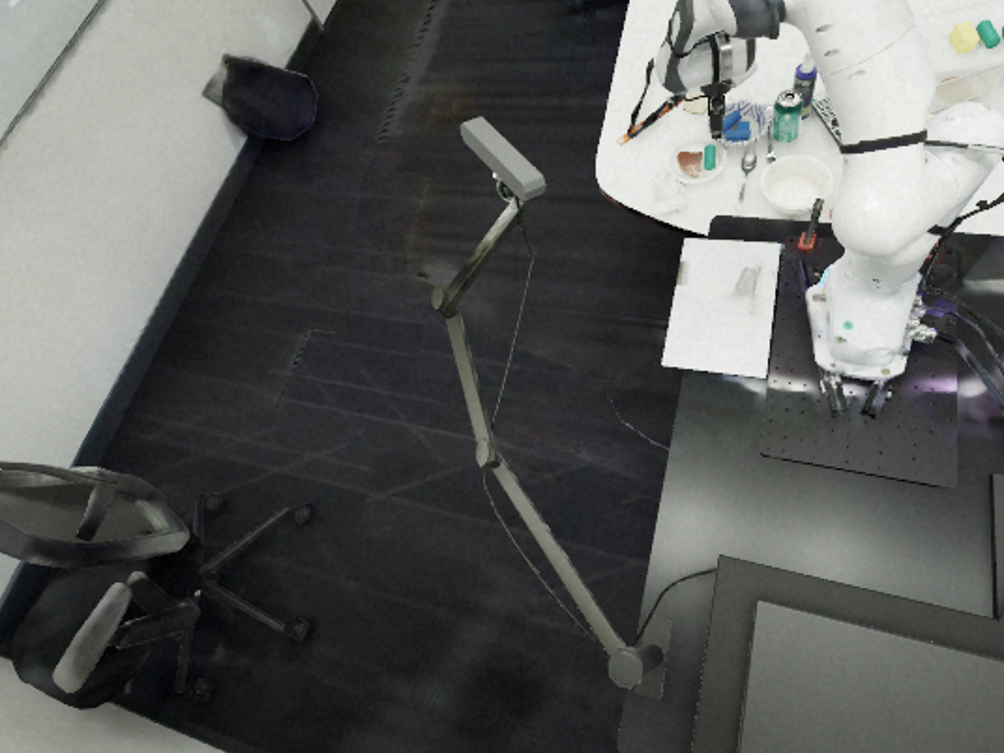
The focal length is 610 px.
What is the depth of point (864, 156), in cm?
75.8
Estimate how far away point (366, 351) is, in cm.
246.4
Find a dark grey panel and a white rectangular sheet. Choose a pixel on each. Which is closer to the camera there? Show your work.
Dark grey panel: at (877, 708), depth ~ 81.4 cm
White rectangular sheet: at (727, 298), depth ~ 121.2 cm
Compare the depths: 81.4 < 121.2
Closer: dark grey panel
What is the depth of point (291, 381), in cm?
248.8
